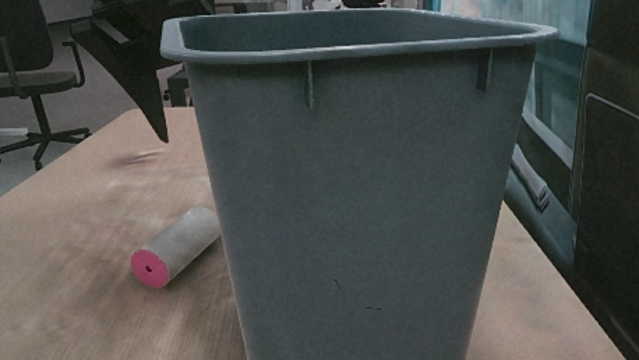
I want the one farther from the camera, the white lint roller refill near (163, 261) or the grey trash bin near (331, 162).
Answer: The white lint roller refill
how far away is the spot at pixel (381, 154) from the camera in this shot
Answer: 23.8 cm
Looking at this photo, is the spot at pixel (477, 317) or the spot at pixel (535, 27) farther from where the picture was taken?
Answer: The spot at pixel (477, 317)
Which is closer to the camera if you compare the spot at pixel (345, 263) and the spot at pixel (218, 336)?
Answer: The spot at pixel (345, 263)
Depth to the spot at pixel (222, 119), please.
Answer: 22.0 cm
